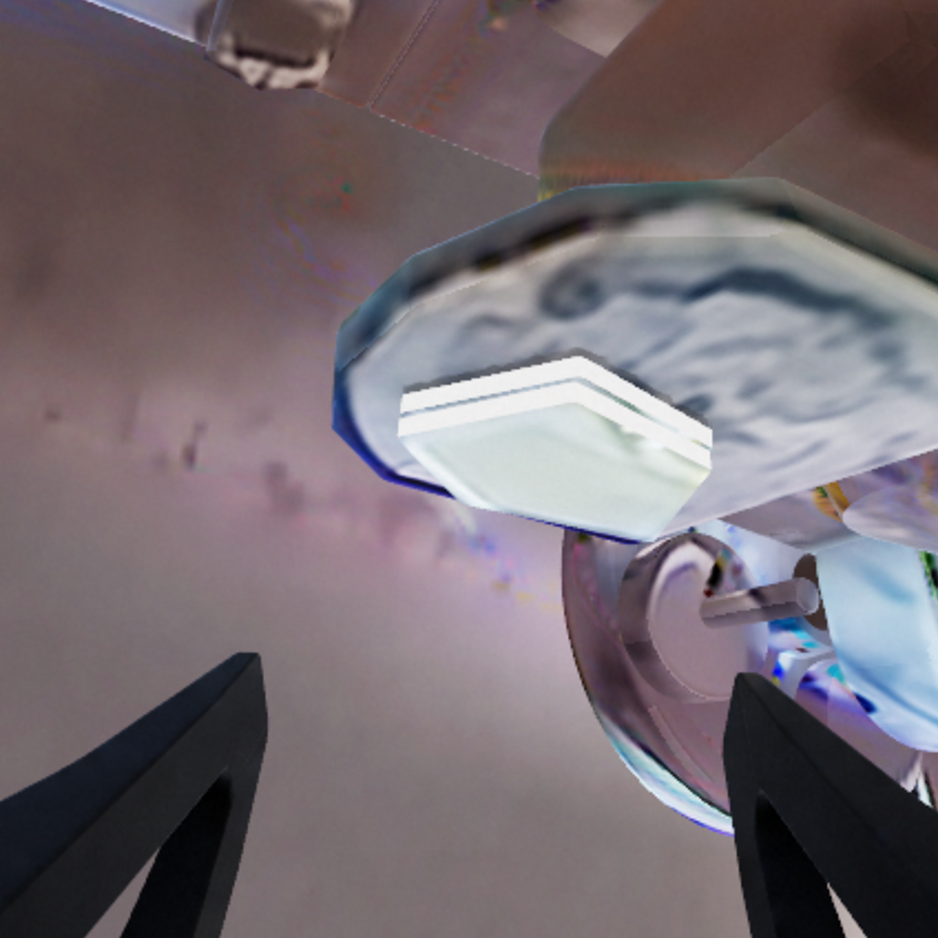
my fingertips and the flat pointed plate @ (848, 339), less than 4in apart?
yes
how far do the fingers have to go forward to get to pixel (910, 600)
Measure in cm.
6.8cm from the fingertips.
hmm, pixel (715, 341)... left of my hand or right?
Right for pixel (715, 341).
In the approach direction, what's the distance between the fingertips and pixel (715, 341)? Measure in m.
Still 0.015m.
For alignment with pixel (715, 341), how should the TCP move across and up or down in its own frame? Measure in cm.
To line the gripper up with pixel (715, 341) in its own frame, it should move 2.6cm right and 4.5cm up.
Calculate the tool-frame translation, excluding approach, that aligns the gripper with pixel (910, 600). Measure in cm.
It's 8.8cm right and 3.1cm down in the gripper's frame.
